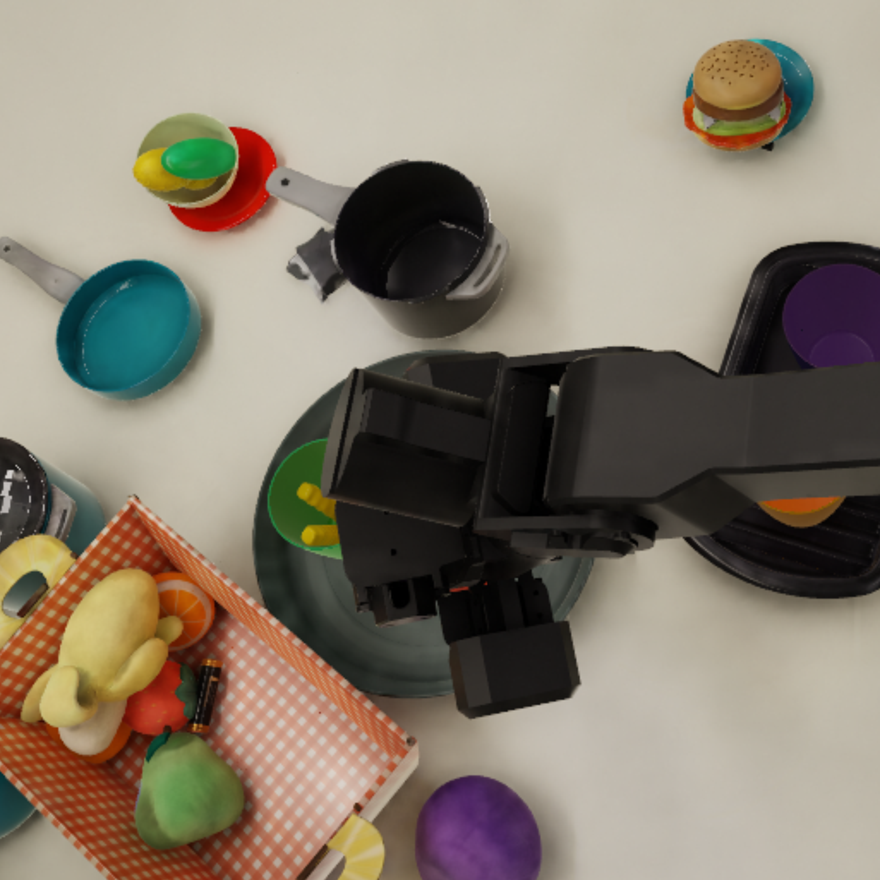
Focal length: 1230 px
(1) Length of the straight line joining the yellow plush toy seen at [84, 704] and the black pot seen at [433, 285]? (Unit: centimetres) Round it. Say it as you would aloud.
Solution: thirty-nine centimetres
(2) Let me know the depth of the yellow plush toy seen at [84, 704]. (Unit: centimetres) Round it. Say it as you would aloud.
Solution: seventy-nine centimetres
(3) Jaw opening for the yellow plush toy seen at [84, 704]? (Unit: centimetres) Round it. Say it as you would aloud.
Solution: six centimetres
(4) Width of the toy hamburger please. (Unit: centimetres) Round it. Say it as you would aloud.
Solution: seven centimetres
